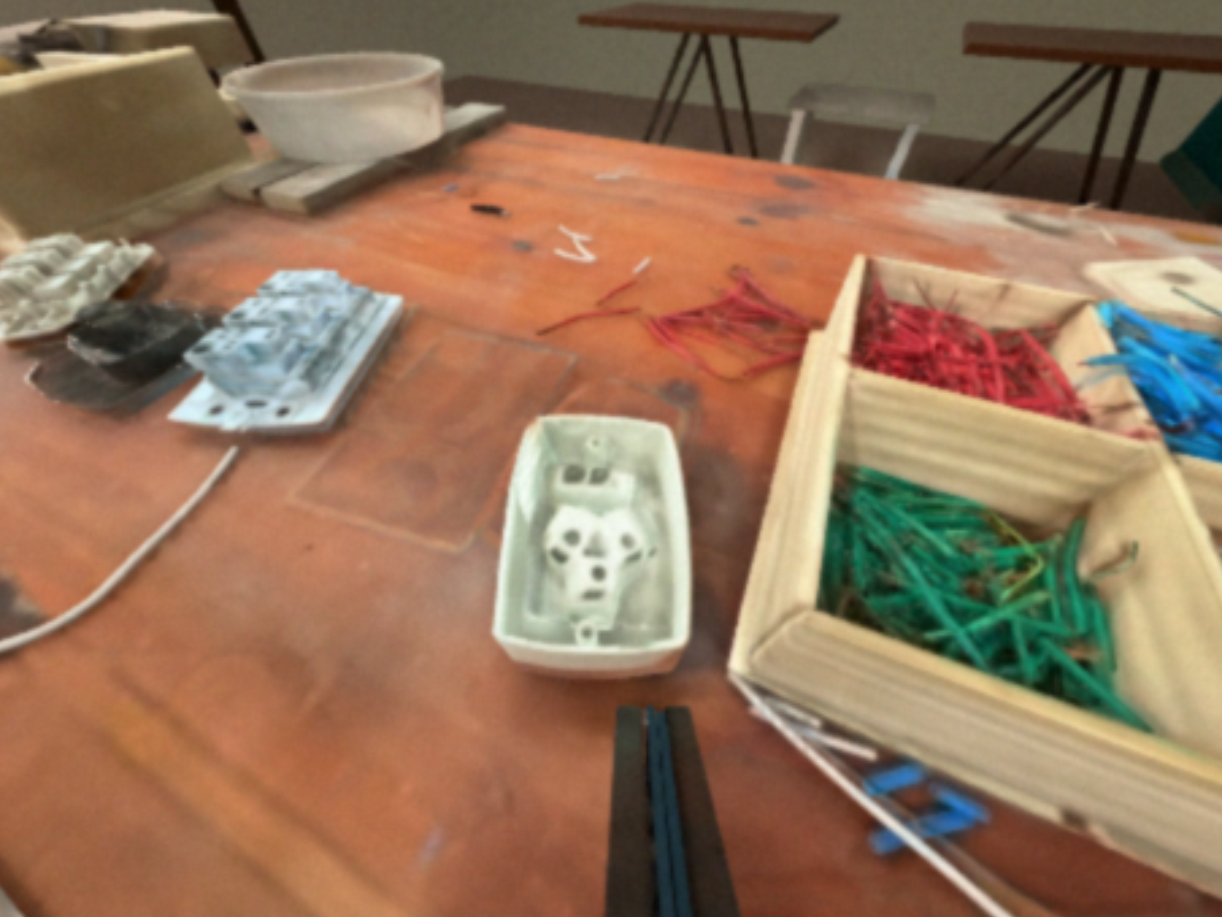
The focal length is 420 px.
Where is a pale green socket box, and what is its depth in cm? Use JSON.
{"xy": [596, 528], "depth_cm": 13.6}
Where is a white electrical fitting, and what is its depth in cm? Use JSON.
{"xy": [279, 347], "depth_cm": 19.5}
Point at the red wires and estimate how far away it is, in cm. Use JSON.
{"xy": [998, 377], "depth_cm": 15.1}
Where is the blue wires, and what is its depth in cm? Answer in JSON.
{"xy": [1193, 404], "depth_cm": 13.5}
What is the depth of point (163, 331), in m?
0.22
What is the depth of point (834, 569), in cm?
14.4
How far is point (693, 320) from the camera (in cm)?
25.6
